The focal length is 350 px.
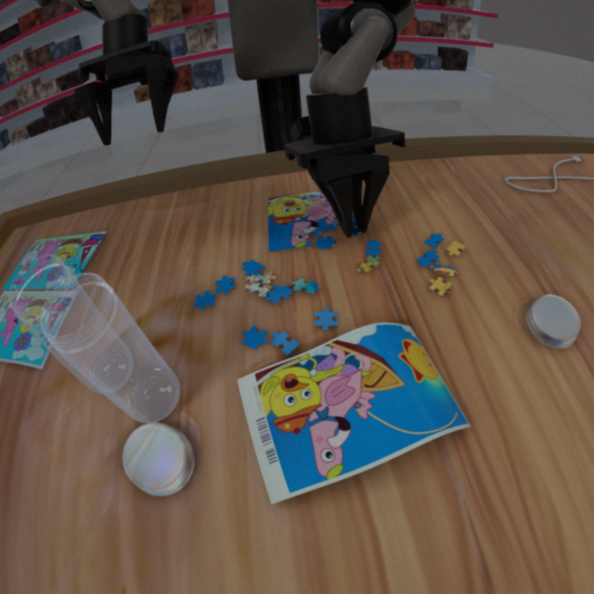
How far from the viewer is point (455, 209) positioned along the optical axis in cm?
38.4

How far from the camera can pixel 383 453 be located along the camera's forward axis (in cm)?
20.5

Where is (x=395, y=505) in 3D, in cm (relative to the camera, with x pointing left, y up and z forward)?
(-5.9, -14.2, 20.0)

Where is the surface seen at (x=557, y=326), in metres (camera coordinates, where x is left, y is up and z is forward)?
(-0.228, -0.035, 0.249)

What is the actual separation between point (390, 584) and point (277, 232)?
34.6 centimetres

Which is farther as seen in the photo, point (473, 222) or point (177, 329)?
point (473, 222)

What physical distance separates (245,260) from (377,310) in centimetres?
14.7

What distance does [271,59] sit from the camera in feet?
1.821

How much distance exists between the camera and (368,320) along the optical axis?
0.982 feet

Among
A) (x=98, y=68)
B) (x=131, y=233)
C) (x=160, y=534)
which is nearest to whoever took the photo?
(x=160, y=534)

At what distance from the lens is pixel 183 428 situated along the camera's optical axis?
0.828ft

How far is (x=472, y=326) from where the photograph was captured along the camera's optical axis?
0.280 meters

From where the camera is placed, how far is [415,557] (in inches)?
6.84

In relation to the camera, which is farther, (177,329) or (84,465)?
(177,329)

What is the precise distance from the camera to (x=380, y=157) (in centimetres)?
28.6

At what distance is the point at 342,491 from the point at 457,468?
3.16 inches

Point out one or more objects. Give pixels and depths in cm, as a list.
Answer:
- silver lid [150, 454]: 22.8 cm
- partly built cartoon jigsaw puzzle [308, 213]: 40.1 cm
- clear plastic jar [97, 326]: 17.4 cm

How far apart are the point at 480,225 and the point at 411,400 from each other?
24.8 cm
